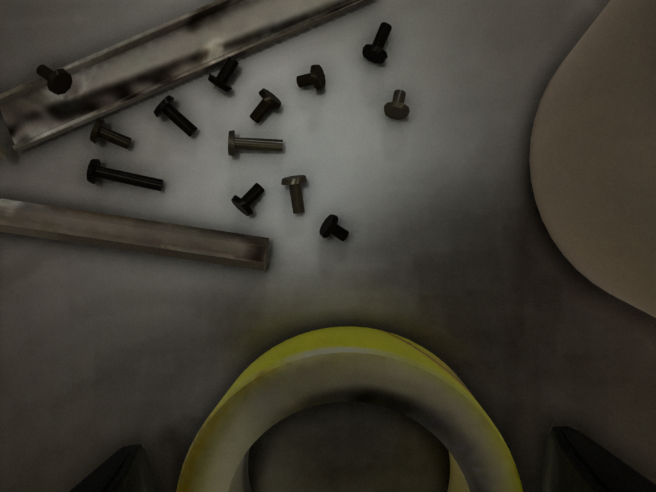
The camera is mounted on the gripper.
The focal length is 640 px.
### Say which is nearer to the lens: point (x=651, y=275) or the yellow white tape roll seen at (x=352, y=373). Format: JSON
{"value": "point (x=651, y=275)"}

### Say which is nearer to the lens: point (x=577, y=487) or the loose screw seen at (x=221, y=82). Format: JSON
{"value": "point (x=577, y=487)"}

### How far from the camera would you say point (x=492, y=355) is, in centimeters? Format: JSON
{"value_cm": 10.9}

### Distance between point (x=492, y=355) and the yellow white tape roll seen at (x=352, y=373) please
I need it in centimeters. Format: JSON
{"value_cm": 3.3}

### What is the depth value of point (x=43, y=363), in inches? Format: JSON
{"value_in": 4.4}

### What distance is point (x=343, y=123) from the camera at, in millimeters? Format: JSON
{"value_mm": 108}

